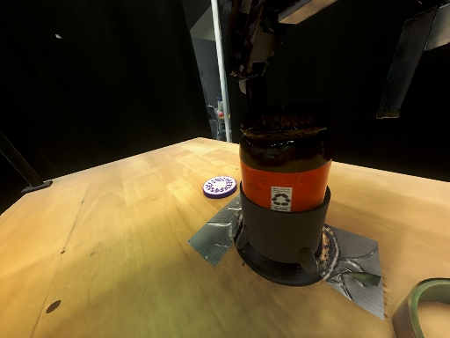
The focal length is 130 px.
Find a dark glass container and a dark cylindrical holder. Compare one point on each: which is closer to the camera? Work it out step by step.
Dark glass container: pixel (290, 143), depth ≈ 8.1 cm
Dark cylindrical holder: pixel (272, 253), depth ≈ 12.1 cm
Comparison: 8.1 < 12.1
Closer to the camera: dark glass container
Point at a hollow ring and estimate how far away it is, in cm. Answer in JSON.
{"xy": [435, 287], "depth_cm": 8.5}
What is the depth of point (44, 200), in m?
0.32
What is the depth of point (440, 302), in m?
0.09
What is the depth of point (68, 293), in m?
0.13
